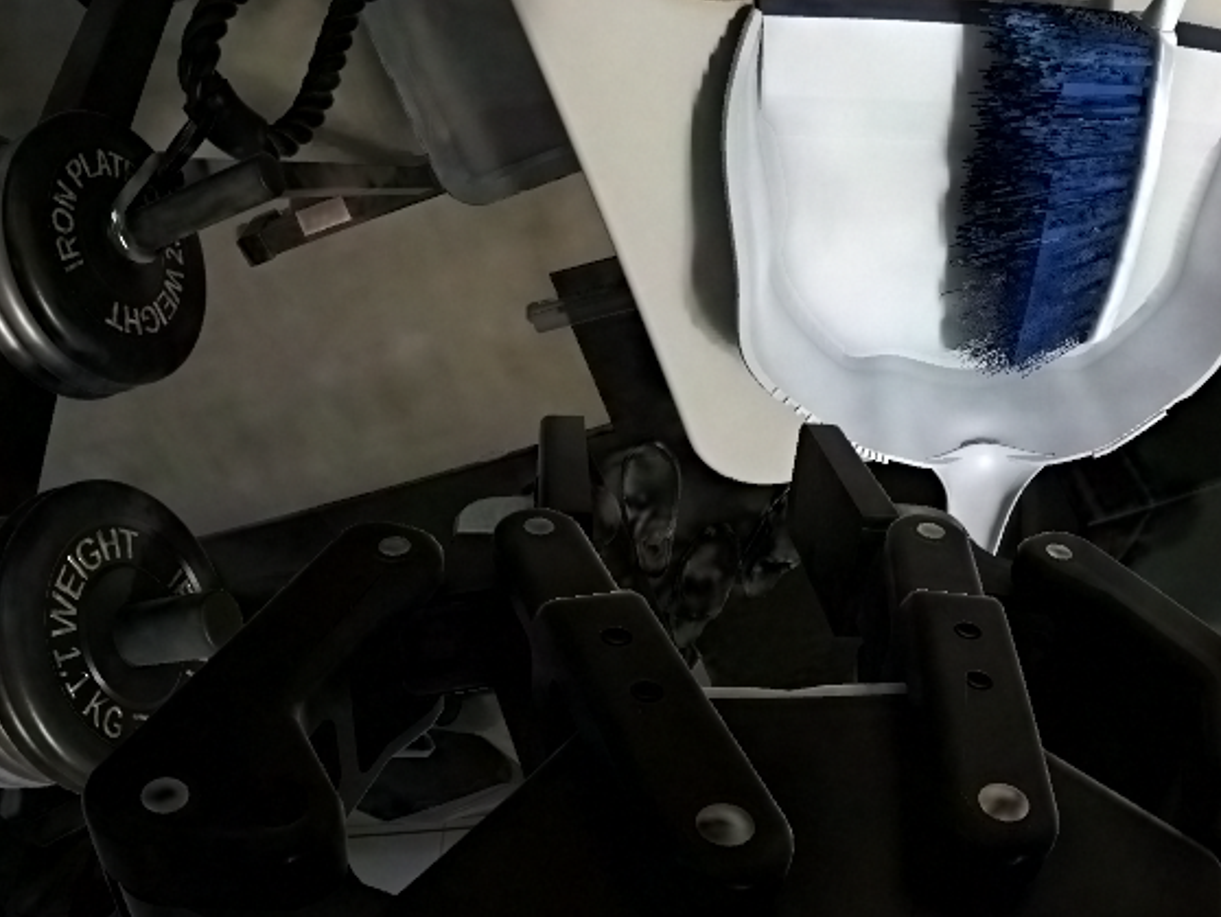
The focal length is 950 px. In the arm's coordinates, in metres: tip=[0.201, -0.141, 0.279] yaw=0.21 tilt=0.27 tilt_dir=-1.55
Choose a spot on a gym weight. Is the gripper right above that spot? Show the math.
Gym weight: at (66, 222)
Going straight down, the gripper lands at: (641, 60)
Error right in the picture ≈ -0.290 m
Error up in the picture ≈ -0.099 m
Picture right, in the arm's axes = (cos(yaw), sin(yaw)) = (cos(0.21), sin(0.21)) = (0.978, 0.208)
Picture up, in the arm's axes = (-sin(yaw), cos(yaw)) = (-0.208, 0.978)
Move = error right × picture right + error up × picture up = -0.290 × (0.978, 0.208) + (-0.099) × (-0.208, 0.978) = (-0.263, -0.157) m
New position = tip + move = (0.201, -0.141) + (-0.263, -0.157) = (-0.062, -0.298) m
Length of the move = √((-0.263)² + (-0.157)²) = 0.306 m
Lined up (within 0.02 m)? 0.306 ≥ 0.02, so no
